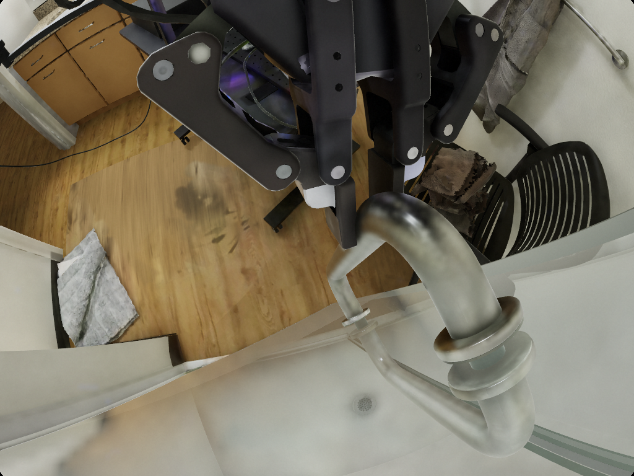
Now find how far the bath mat at (99, 320) is from the black chair at (497, 189). Measure in centimeters.
Answer:
193.8
Now find how far the point at (310, 92) is from the brown towel at (447, 191). Measure in centimeters.
Answer:
69.8
Now find how far the point at (582, 222) is from the point at (337, 196). Measure in centimeters.
Answer:
72.1
Now find how far the point at (84, 295) is from the point at (268, 146). Measure in centimeters.
Answer:
160.4
Now find how far the point at (235, 230) is from the point at (47, 308). Measure in centimeters.
Answer:
122.6
